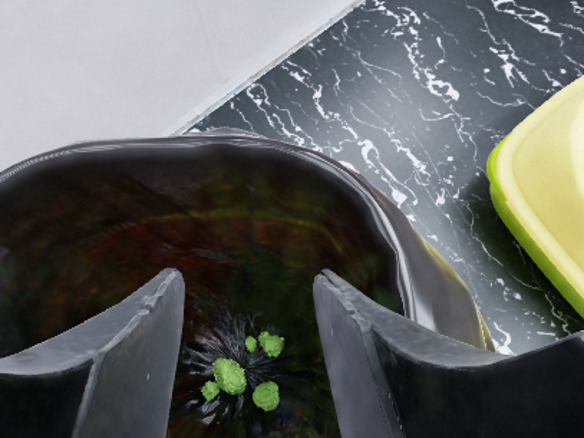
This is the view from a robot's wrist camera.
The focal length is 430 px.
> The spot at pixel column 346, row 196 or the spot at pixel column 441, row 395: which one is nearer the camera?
the spot at pixel column 441, row 395
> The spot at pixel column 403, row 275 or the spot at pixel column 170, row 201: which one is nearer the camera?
the spot at pixel column 403, row 275
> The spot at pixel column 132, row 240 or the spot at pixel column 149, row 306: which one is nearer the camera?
the spot at pixel column 149, row 306
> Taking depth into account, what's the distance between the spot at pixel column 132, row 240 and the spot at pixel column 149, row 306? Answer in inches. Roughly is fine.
10 inches
